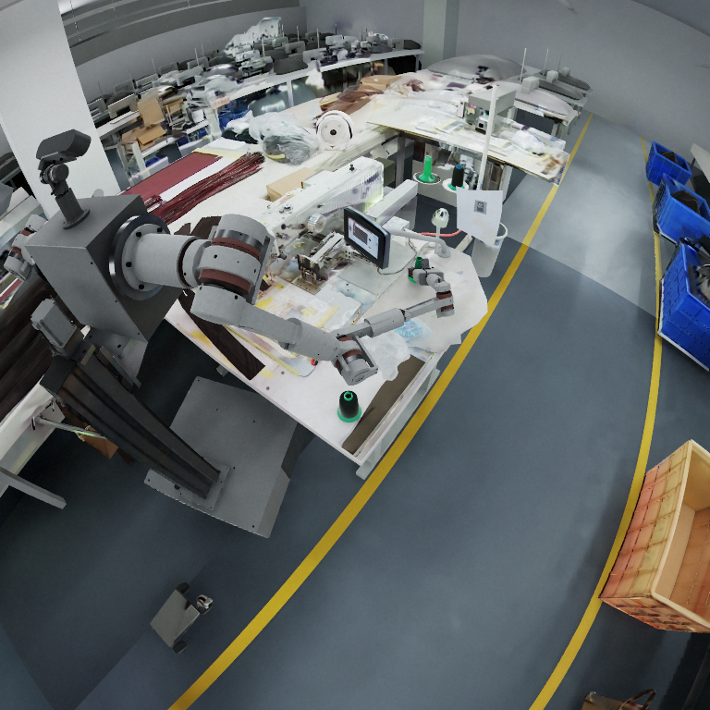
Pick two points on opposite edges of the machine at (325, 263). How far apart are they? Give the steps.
True size ≈ 12.9 cm
Endpoints: (314, 246), (333, 275)
Apparent size = √((333 − 314)² + (275 − 246)²) = 35 px
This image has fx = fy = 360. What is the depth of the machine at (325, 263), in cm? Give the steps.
Depth = focal length × true size ÷ apparent size = 360 × 12.9 ÷ 35 = 132.7 cm
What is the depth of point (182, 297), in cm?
130.4
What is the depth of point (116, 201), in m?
0.562
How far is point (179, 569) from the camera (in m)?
1.407
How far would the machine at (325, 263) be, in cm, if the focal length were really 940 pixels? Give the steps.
Depth = focal length × true size ÷ apparent size = 940 × 12.9 ÷ 35 = 346.5 cm
